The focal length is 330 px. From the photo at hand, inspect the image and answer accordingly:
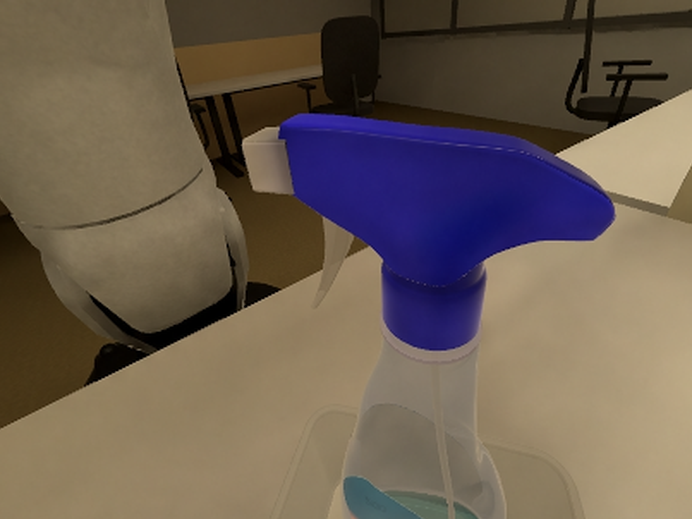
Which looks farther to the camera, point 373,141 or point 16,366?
point 16,366

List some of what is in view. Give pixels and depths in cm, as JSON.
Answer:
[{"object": "spray bottle", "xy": [433, 456], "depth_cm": 13.1}]

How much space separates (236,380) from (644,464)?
0.353 m

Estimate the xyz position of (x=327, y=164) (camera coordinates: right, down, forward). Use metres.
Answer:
(-0.004, -0.025, 0.079)

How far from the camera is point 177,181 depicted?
0.384 m

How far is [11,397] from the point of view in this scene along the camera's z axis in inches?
51.10

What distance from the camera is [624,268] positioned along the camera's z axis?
425 mm

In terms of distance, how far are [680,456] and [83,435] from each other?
1.648ft

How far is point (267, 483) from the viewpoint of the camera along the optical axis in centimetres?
28.1

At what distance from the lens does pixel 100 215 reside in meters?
0.348

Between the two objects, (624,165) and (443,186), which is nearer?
(443,186)

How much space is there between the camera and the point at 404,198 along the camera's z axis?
76 millimetres

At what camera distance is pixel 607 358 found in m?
0.331

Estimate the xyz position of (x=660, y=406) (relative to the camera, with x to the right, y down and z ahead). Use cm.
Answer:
(27.0, 12.0, 29.2)

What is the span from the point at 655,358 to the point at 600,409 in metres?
0.093

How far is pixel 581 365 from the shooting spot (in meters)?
0.328

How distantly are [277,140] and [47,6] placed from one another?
309 millimetres
